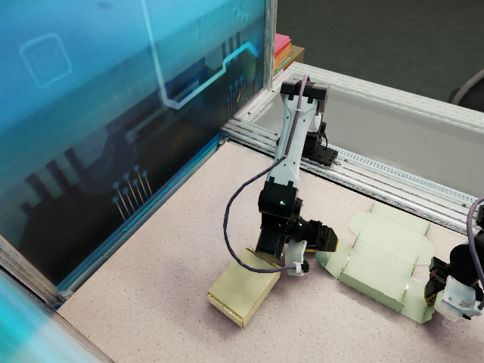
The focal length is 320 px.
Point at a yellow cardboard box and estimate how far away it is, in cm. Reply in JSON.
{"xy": [237, 305], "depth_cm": 69.6}
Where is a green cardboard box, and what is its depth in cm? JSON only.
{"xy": [378, 279], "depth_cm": 76.9}
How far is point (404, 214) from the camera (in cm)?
88.4
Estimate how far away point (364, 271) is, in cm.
78.4
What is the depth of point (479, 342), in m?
0.674
